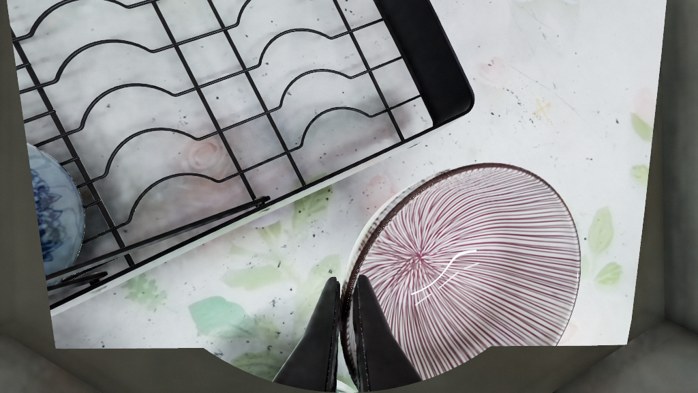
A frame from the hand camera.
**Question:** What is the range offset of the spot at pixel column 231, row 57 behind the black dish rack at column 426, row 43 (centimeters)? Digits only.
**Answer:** 3.3

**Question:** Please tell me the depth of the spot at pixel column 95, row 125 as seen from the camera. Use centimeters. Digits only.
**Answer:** 19.7

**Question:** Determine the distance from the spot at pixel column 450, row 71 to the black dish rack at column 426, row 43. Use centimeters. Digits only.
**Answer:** 3.0

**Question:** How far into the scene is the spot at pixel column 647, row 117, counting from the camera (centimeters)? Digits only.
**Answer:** 29.1

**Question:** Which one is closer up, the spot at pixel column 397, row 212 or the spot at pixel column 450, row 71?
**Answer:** spot at pixel column 397, row 212

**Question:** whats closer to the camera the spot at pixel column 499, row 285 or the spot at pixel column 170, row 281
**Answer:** spot at pixel column 499, row 285

